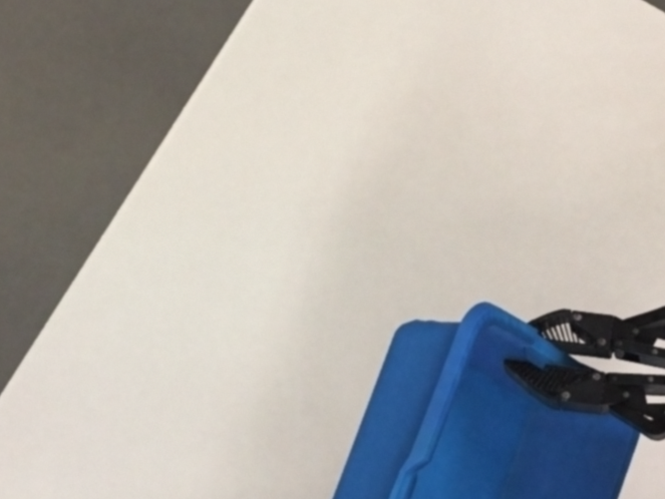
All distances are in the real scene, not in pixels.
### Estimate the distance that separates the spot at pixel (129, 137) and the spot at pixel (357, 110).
My estimate is 0.8 m.

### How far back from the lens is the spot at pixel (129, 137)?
Roughly 3.9 m from the viewpoint.

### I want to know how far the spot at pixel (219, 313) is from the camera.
I'd estimate 3.1 m.

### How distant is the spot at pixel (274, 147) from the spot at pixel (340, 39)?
About 0.1 m apart.

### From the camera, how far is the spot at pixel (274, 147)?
Its depth is about 3.1 m.

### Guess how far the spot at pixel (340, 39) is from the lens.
The spot at pixel (340, 39) sits about 3.2 m away.

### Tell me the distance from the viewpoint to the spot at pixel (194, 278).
That's 3.1 m.

